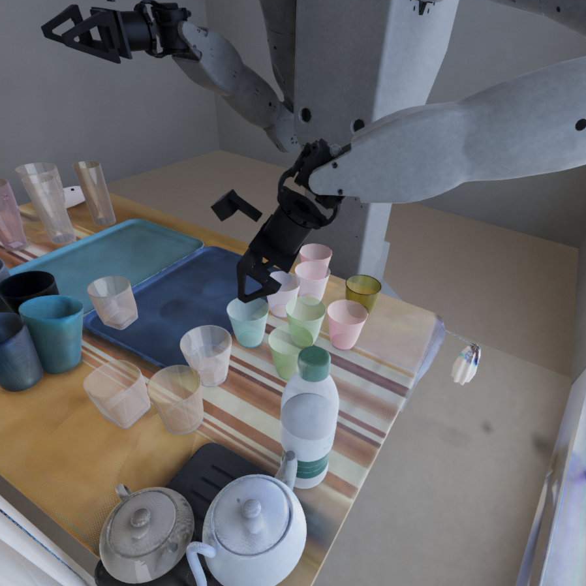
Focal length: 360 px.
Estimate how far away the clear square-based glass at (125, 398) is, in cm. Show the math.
Physical span: about 9.4 cm
Edges: (100, 365), (139, 417)
Span in the image = sqrt((139 - 100)^2 + (417 - 365)^2) = 65 px
Depth = focal length * physical span / span in the image = 360 * 9.4 / 65 = 52.1 cm
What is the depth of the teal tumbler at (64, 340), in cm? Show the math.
Physical span: about 12.2 cm
Edges: (45, 295), (75, 366)
Span in the image = sqrt((75 - 45)^2 + (366 - 295)^2) = 77 px
Depth = focal length * physical span / span in the image = 360 * 12.2 / 77 = 57.0 cm
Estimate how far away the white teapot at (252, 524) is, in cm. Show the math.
Physical span: about 10.0 cm
Edges: (202, 531), (304, 517)
Span in the image = sqrt((304 - 202)^2 + (531 - 517)^2) = 103 px
Depth = focal length * physical span / span in the image = 360 * 10.0 / 103 = 35.0 cm
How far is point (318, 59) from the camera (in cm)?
66.6
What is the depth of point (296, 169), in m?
0.450
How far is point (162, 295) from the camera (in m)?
0.767
